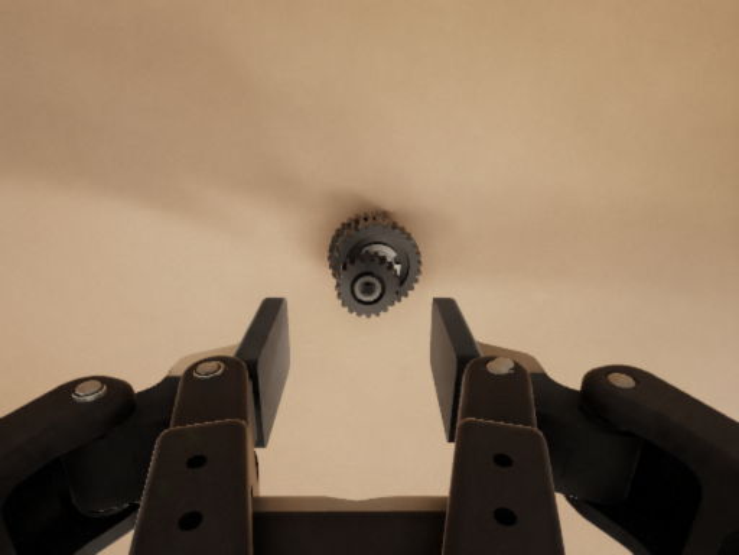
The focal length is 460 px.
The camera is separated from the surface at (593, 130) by 6.8 in.
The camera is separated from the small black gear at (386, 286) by 6.2 in.
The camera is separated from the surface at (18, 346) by 7.8 in.
